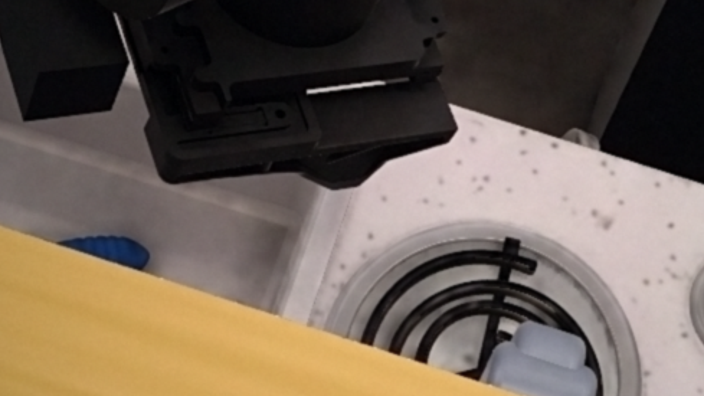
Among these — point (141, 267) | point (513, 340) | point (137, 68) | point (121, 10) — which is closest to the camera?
point (513, 340)

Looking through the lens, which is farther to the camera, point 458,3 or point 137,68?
point 458,3

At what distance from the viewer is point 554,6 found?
1.443m

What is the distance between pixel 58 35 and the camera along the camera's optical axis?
0.458 metres

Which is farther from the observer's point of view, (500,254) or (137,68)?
(500,254)

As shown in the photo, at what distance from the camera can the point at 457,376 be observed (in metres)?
0.245

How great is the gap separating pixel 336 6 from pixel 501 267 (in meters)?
0.229

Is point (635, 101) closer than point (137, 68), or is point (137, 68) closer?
point (137, 68)

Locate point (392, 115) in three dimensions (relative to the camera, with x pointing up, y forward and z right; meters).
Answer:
(0.026, 0.551, 0.013)

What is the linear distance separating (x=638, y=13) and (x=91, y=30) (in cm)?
80.1

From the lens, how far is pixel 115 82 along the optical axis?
0.469 metres

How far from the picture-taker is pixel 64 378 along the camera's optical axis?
0.796 feet

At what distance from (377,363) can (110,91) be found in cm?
24.4

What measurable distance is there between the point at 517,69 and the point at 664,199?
69.7 cm

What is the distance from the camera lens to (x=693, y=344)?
0.713 m

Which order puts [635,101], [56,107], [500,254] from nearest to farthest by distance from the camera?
1. [56,107]
2. [500,254]
3. [635,101]

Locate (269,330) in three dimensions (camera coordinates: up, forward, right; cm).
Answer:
(-1.9, 24.6, -1.2)

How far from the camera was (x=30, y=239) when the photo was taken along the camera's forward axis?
24.9 centimetres

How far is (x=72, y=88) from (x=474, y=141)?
0.304 metres

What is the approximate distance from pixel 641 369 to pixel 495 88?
72.5 cm

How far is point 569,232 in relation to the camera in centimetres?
72.8

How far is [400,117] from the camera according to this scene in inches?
21.72

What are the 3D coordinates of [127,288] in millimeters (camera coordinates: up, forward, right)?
(-13, 247, -32)
